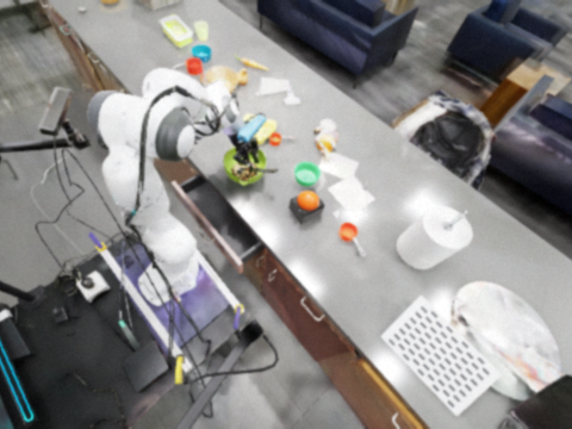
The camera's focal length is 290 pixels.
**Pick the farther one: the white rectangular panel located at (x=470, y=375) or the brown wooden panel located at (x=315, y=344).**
The more distant is the brown wooden panel.

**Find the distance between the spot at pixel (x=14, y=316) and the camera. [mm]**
Its depth is about 963 millimetres.

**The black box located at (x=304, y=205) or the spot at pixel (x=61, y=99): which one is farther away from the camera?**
The black box located at (x=304, y=205) is more distant.

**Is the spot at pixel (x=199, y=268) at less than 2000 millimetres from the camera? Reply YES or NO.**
YES

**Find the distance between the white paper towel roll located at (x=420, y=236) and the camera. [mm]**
Estimated at 1023 millimetres.

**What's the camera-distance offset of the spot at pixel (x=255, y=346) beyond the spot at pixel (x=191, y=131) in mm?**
by 1195 millimetres

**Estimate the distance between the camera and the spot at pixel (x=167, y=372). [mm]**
The spot at pixel (x=167, y=372) sits about 934 millimetres away.

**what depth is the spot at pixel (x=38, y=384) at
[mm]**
Depth: 878 millimetres.

